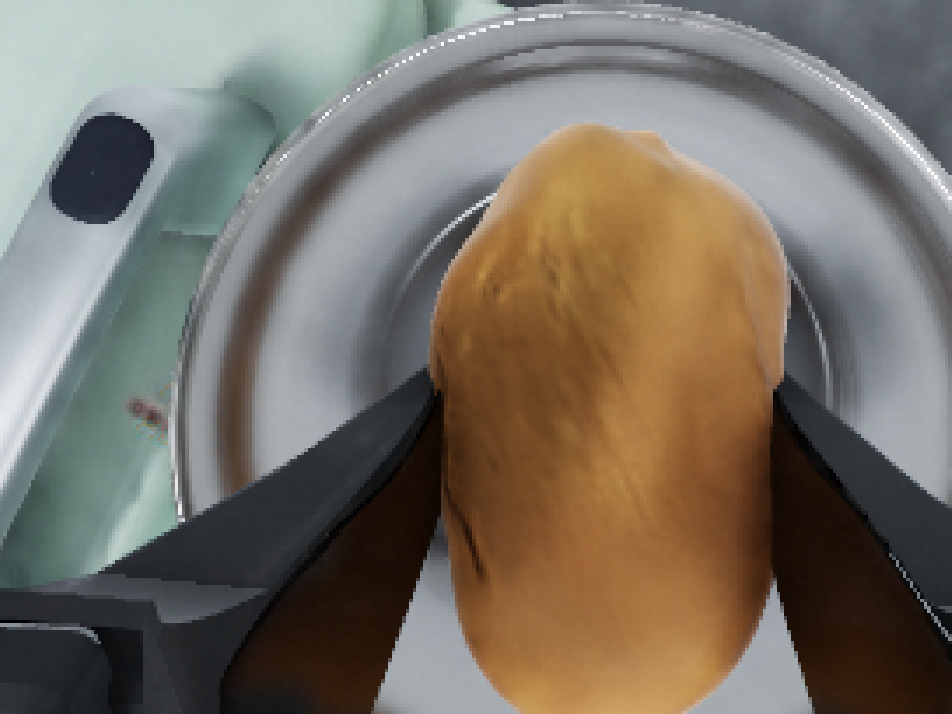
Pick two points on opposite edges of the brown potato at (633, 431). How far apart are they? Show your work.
Real size ≈ 4.4 cm
Opposite edges: (445, 420), (769, 440)
Size in pixels = sqrt((769 - 445)^2 + (440 - 420)^2) = 325 px
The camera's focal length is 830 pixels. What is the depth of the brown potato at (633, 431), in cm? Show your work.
Depth = focal length * real size / size in pixels = 830 * 4.4 / 325 = 11.2 cm
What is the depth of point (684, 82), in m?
0.173
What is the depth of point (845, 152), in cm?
16.9
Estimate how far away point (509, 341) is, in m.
0.111
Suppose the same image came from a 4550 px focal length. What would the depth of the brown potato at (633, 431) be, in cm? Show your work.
Depth = focal length * real size / size in pixels = 4550 * 4.4 / 325 = 61.6 cm
